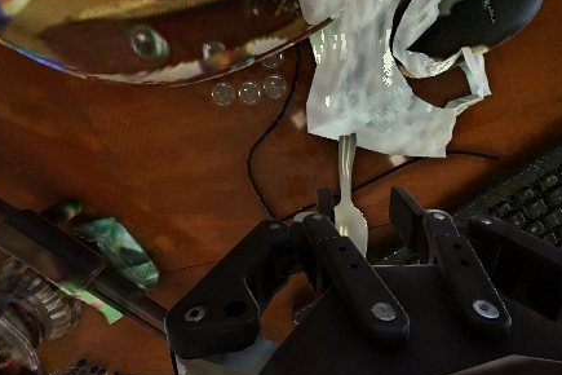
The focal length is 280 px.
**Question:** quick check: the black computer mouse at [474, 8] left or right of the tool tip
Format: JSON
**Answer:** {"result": "right"}

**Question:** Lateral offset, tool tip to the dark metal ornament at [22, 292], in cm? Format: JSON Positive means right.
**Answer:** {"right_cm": -26.3}

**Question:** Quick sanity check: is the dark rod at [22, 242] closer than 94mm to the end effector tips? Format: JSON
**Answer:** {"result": false}

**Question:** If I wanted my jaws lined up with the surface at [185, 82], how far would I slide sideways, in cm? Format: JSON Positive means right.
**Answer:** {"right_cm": -10.4}

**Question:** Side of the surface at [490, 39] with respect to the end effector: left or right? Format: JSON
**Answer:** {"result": "right"}

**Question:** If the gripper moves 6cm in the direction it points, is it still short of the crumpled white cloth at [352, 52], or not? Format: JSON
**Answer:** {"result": false}

